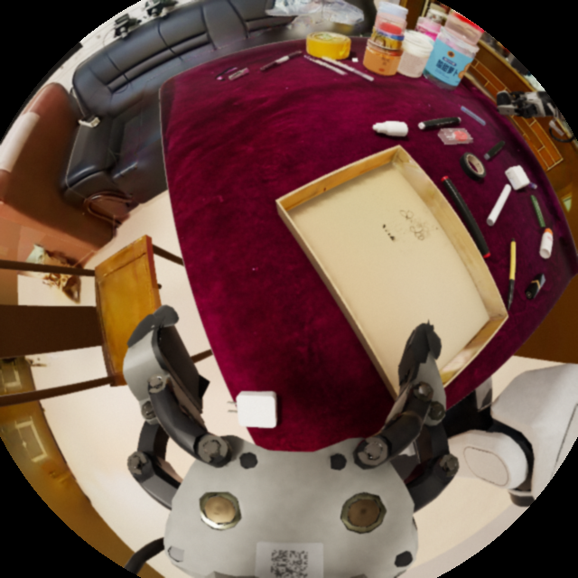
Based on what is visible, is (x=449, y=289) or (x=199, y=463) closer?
(x=199, y=463)

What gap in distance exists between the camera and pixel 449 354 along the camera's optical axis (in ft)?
0.829

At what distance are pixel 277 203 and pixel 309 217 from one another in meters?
0.053

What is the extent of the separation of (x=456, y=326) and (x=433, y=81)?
0.606 meters

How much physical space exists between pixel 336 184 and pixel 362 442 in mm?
301

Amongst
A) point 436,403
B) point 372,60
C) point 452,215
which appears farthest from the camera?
point 372,60

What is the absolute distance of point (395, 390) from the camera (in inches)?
8.59

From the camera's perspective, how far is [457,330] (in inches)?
10.06

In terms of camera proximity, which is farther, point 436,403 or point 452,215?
point 452,215

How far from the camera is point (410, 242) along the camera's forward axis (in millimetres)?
272

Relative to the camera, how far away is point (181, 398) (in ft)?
0.244

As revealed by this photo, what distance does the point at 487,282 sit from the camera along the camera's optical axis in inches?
9.27

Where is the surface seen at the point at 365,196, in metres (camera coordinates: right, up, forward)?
(0.107, 0.129, 0.282)

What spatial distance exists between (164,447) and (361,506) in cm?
7.8

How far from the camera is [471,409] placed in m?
0.502

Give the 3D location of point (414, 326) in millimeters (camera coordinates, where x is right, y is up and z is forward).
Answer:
(165, -49, 260)

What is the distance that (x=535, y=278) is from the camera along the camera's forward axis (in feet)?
0.817
